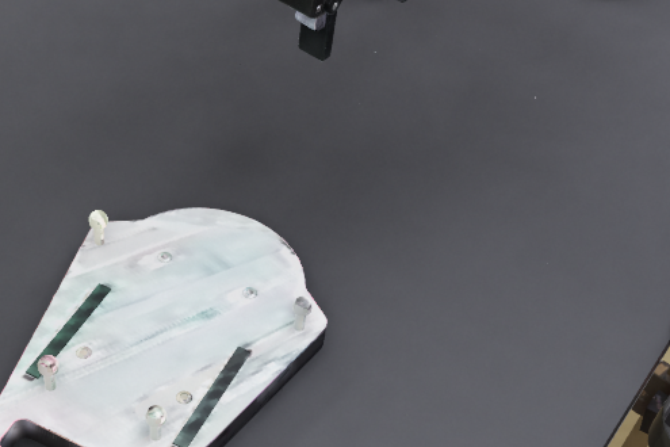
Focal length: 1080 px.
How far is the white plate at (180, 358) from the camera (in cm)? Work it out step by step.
Actual span ~ 16.0 cm
Edges: (44, 312), (246, 424)
Apparent span = sqrt((246 - 44)**2 + (424 - 312)**2) = 231 px
Depth = focal length * actual span / apparent span = 1080 * 16.0 / 231 = 74.8 cm
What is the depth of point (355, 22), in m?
1.023
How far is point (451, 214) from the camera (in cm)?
86.7
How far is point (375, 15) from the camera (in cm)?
103.3
